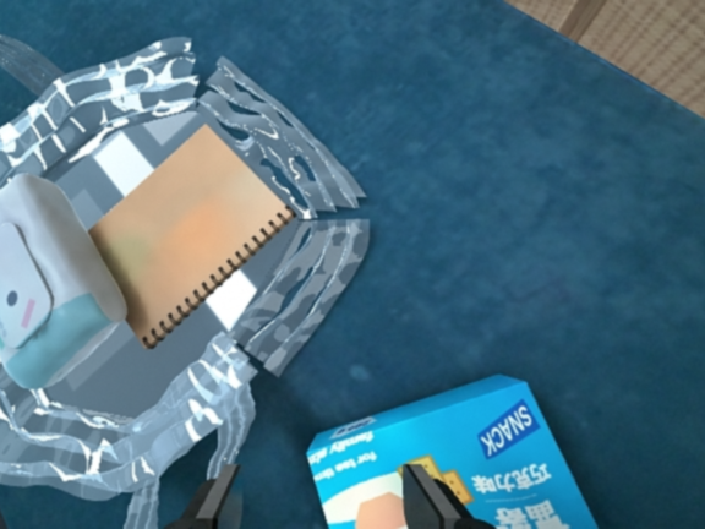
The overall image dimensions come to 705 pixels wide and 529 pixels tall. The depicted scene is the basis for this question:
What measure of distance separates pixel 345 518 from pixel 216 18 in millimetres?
518

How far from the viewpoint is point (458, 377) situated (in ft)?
0.938

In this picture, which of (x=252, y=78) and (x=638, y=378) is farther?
(x=252, y=78)

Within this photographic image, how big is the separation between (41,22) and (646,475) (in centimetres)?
80.7

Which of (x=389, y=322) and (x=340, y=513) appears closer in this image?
(x=340, y=513)

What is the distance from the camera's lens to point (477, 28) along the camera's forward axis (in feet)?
1.170

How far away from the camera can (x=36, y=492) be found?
10.74 inches

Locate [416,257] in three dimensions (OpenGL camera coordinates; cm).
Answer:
(5.4, 0.6, -30.8)

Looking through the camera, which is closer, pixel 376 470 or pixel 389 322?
pixel 376 470

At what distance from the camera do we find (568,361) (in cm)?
28.7

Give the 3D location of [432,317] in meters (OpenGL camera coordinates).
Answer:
(0.065, -0.046, -0.297)

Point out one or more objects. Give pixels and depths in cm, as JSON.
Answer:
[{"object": "clear plastic bag", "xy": [92, 420], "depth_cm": 27.3}, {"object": "tan spiral notebook", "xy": [171, 273], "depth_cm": 30.0}]

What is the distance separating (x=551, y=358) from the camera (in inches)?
11.31

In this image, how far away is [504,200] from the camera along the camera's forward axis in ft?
1.039

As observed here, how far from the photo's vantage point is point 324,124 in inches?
13.46

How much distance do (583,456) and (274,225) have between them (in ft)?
0.991

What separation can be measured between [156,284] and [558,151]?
0.392m

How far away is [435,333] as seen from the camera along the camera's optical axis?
29.4 cm
